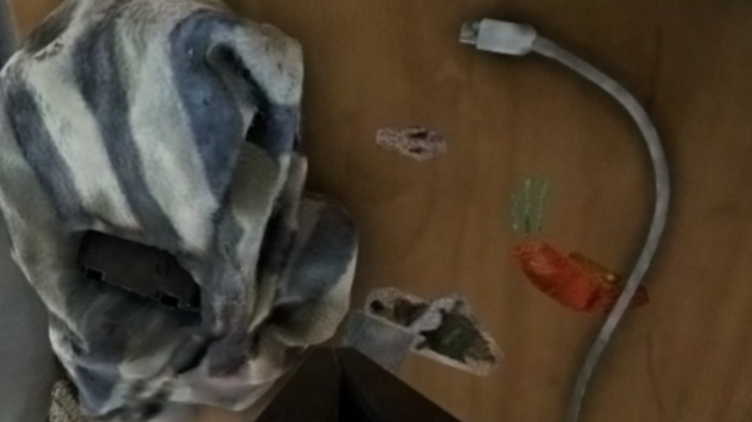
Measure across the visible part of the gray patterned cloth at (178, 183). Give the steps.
True span ≈ 14.2 cm
Edge pixels: (8, 236), (304, 145)
Span in the image = √((304 − 8)² + (236 − 145)²) = 310 px
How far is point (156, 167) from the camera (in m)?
0.196
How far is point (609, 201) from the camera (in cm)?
19.5
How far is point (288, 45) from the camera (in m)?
0.189
